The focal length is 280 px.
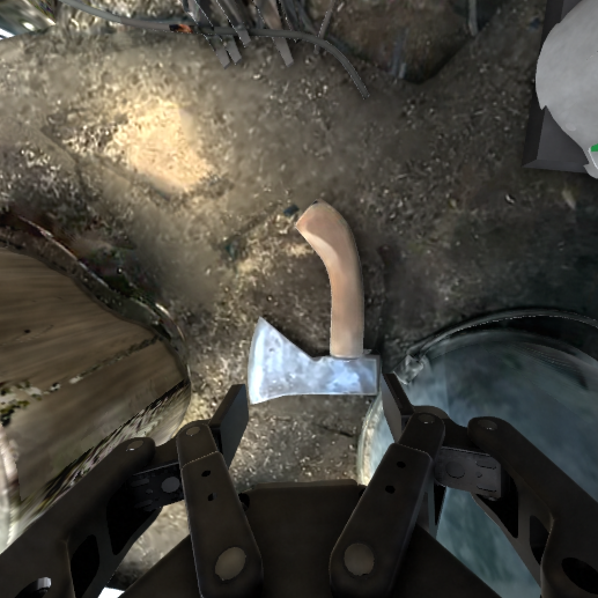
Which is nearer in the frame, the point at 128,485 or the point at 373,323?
the point at 128,485

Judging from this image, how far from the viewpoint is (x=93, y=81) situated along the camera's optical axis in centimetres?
29.4

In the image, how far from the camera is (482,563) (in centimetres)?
16.9

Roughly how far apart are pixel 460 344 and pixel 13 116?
53.7 centimetres

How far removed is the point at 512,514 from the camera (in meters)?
0.089

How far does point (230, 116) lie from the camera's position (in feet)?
0.929

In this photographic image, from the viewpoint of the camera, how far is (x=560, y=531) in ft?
0.200

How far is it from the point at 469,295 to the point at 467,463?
23.4 centimetres

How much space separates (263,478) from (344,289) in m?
0.238

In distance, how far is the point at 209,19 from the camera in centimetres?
26.4

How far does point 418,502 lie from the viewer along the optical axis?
0.233 feet

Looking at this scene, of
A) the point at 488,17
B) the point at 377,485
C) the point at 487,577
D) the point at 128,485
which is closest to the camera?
the point at 377,485

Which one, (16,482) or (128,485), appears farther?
(16,482)

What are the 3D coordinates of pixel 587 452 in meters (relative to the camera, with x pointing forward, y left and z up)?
(0.164, -0.169, -0.088)

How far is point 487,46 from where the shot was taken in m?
0.250

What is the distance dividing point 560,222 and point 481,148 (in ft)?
0.358

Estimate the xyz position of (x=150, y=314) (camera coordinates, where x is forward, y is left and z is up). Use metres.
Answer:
(0.321, 0.161, -0.013)
